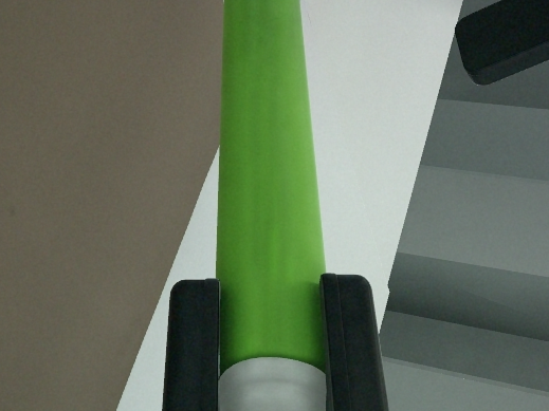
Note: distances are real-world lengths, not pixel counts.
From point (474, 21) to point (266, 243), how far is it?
12.0 cm

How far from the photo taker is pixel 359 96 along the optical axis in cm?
109.2

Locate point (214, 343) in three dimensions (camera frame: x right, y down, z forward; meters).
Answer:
(-0.007, 0.016, 0.100)

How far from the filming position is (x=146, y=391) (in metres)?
0.624

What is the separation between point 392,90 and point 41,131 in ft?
2.873

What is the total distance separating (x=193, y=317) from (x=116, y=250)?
45.7cm

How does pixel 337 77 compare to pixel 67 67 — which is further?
pixel 337 77

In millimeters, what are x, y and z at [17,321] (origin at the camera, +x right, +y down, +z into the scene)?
(-142, 64, 459)

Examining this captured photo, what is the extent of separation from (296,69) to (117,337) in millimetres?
450

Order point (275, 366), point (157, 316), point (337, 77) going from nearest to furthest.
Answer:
point (275, 366) < point (157, 316) < point (337, 77)

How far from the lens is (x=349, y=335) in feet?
0.329

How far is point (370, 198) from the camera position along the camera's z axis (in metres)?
1.234

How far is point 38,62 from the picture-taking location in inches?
17.46

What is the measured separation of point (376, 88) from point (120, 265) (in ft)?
2.257

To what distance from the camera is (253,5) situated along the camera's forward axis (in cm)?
15.8

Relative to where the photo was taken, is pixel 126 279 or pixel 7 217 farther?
pixel 126 279

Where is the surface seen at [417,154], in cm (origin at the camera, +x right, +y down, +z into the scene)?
(25.5, -9.1, 151.9)

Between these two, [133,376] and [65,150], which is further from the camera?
[133,376]

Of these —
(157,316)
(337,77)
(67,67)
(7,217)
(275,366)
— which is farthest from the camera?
(337,77)

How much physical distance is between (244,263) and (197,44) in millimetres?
524

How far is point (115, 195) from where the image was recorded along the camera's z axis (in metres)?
0.539

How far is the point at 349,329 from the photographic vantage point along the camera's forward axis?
101 mm

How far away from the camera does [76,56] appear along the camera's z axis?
47.6 cm
